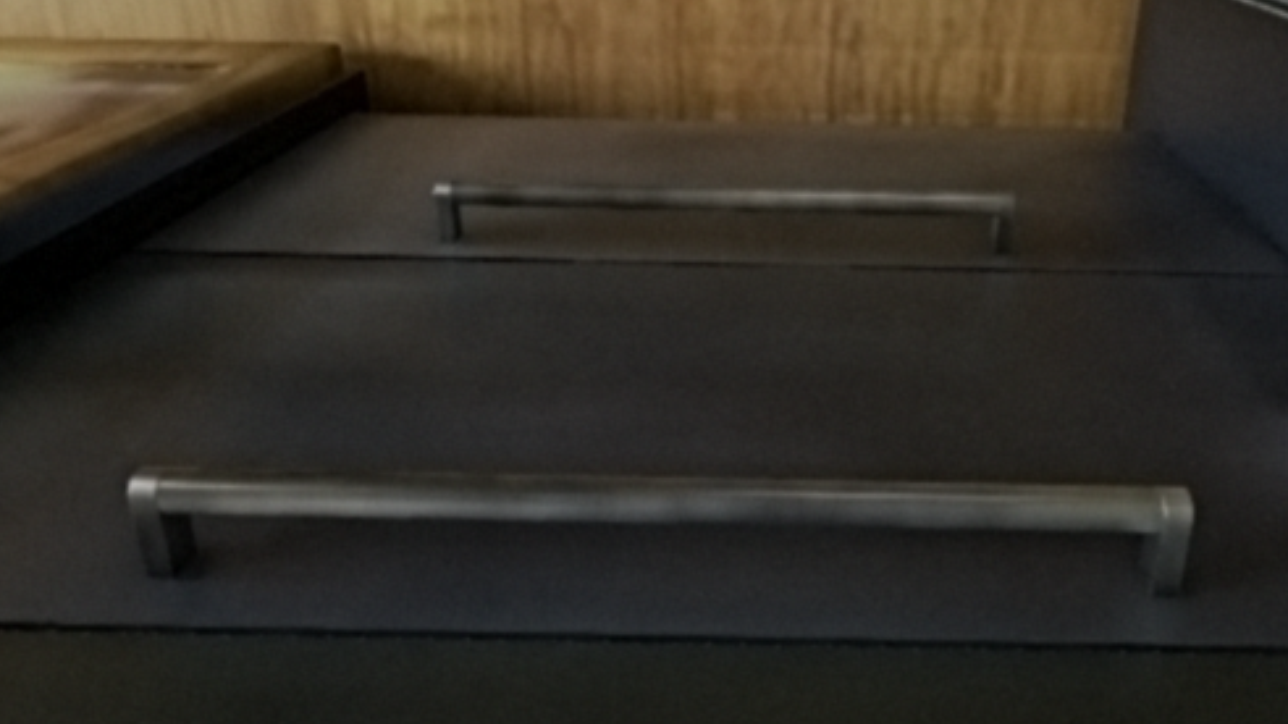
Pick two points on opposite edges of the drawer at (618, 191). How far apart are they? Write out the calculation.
Actual size ≈ 66.1 cm
Opposite edges: (236, 183), (1222, 204)
Size in pixels = √((1222 - 236)² + (204 - 183)²) = 986 px
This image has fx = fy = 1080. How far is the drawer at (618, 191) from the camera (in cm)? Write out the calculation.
Distance = focal length × actual size / size in pixels = 1080 × 66.1 / 986 = 72.4 cm
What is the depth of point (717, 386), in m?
0.47
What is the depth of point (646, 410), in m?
0.45
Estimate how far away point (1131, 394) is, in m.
0.47
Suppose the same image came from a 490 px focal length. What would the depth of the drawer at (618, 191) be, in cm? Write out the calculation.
Distance = focal length × actual size / size in pixels = 490 × 66.1 / 986 = 32.8 cm
